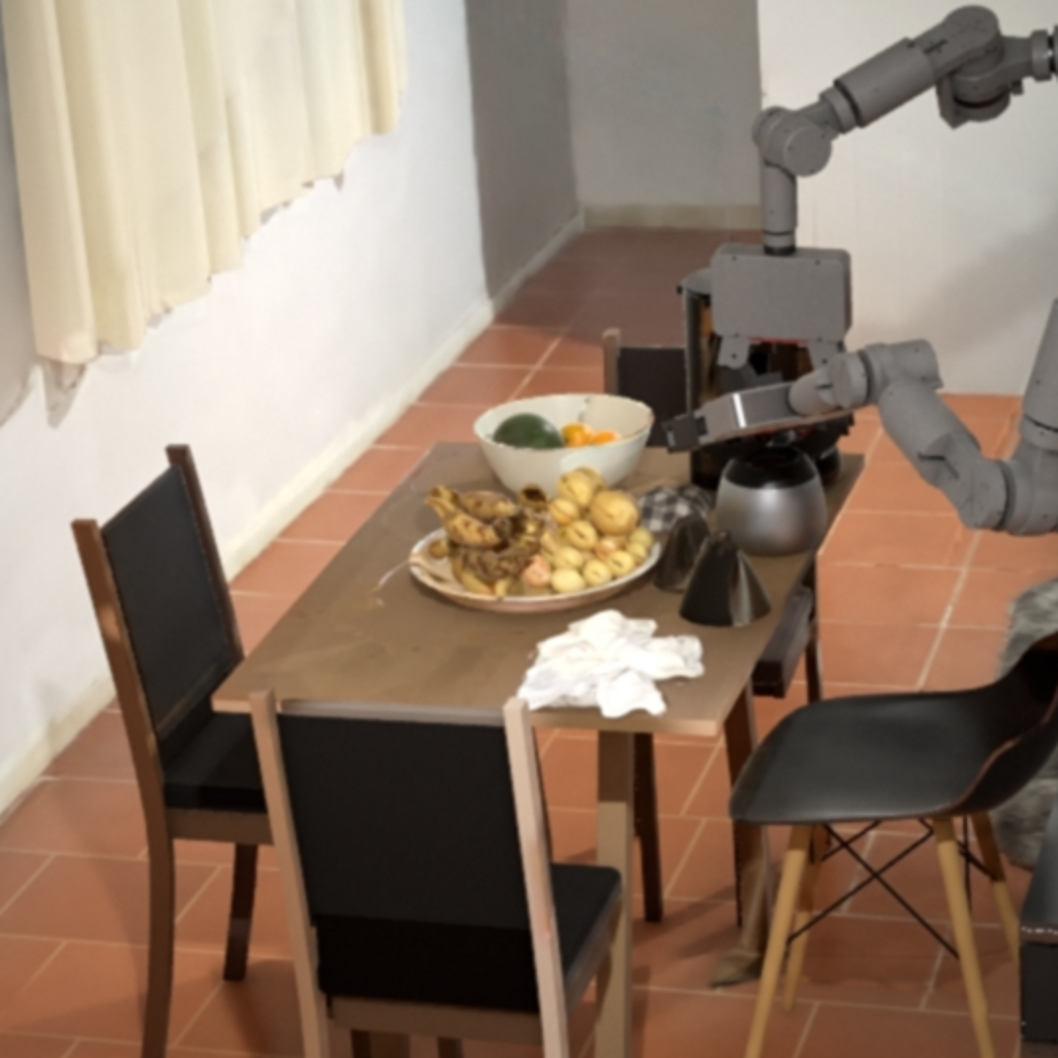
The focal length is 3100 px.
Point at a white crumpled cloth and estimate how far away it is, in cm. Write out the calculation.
Position in the image: (583, 658)
Opposite edges: (537, 657), (702, 672)
Apparent size = √((702 − 537)² + (672 − 657)²) = 166 px
Real size ≈ 20.7 cm
Distance = focal length × real size / apparent size = 3100 × 20.7 / 166 = 386.6 cm
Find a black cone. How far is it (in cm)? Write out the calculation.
Position in the image: (735, 603)
Opposite edges: (679, 609), (751, 566)
Apparent size = √((751 − 679)² + (609 − 566)²) = 84 px
Real size ≈ 10.7 cm
Distance = focal length × real size / apparent size = 3100 × 10.7 / 84 = 394.9 cm
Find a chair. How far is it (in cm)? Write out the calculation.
Position in the image: (391, 843)
Opposite edges: (300, 1004), (595, 971)
Apparent size = √((595 − 300)² + (1004 − 971)²) = 297 px
Real size ≈ 35.4 cm
Distance = focal length × real size / apparent size = 3100 × 35.4 / 297 = 369.5 cm
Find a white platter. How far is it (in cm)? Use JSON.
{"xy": [443, 581], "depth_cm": 398.3}
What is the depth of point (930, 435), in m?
3.365
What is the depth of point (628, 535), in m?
3.946
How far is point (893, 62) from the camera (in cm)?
386.9
